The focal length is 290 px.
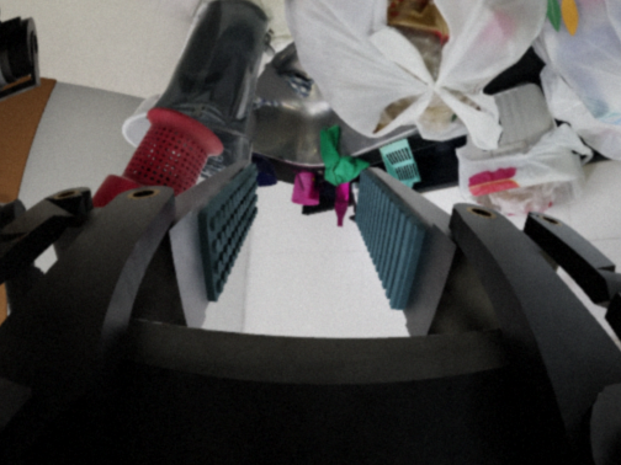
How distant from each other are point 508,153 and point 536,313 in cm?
47.5

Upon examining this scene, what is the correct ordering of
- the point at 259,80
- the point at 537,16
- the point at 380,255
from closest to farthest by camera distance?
1. the point at 380,255
2. the point at 537,16
3. the point at 259,80

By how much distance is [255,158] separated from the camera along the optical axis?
0.813 meters

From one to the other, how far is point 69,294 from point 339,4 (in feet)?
0.657

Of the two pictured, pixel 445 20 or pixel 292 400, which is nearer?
pixel 292 400

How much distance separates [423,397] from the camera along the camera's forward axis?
0.68 inches

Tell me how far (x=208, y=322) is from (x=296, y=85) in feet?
3.899

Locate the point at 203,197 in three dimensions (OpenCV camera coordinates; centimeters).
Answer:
(-2.4, -0.8, 6.1)

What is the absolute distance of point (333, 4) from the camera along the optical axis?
0.146 meters

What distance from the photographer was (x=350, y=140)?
30.43 inches

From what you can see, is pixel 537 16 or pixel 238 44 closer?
pixel 537 16

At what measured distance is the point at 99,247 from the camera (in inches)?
0.98

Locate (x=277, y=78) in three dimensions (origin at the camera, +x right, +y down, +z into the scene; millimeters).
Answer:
(-95, -454, 757)

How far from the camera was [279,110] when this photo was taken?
0.826m

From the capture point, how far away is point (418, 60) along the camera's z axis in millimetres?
151

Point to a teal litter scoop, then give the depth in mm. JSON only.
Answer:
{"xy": [401, 147], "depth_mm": 662}

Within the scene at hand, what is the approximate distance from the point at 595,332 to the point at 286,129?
0.899 meters

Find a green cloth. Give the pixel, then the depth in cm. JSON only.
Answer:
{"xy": [340, 162], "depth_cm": 79.9}

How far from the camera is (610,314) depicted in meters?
0.021
